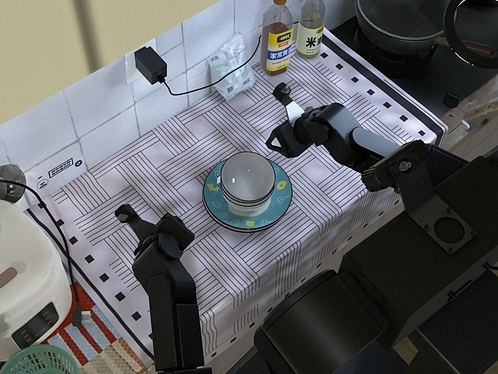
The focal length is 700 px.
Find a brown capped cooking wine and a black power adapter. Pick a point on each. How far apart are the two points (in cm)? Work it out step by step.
Brown capped cooking wine: pixel (273, 24), depth ≈ 163.5 cm
Black power adapter: pixel (154, 69), depth ≈ 141.5 cm
Difference in the image plane ≈ 28.7 cm
Depth difference = 163.5 - 141.5 = 22.0 cm
Distance = sqrt(difference in the image plane^2 + depth difference^2) = sqrt(28.7^2 + 22.0^2) = 36.2 cm
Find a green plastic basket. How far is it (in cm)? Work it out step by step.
Position in the image: (53, 348)
Edge pixels: (8, 359), (73, 359)
Span in pixels = 73 - 8 = 65 px
True span ≈ 11.9 cm
Depth = focal length * true span / span in pixels = 700 * 11.9 / 65 = 128.2 cm
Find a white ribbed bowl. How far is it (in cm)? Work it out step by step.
Position in the image: (252, 185)
Edge pixels: (220, 177), (275, 177)
Span in pixels = 275 - 220 = 55 px
True span ≈ 11.7 cm
Depth = focal length * true span / span in pixels = 700 * 11.7 / 55 = 148.9 cm
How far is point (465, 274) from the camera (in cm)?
90.2
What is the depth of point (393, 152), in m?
0.94
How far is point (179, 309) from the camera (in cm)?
111.9
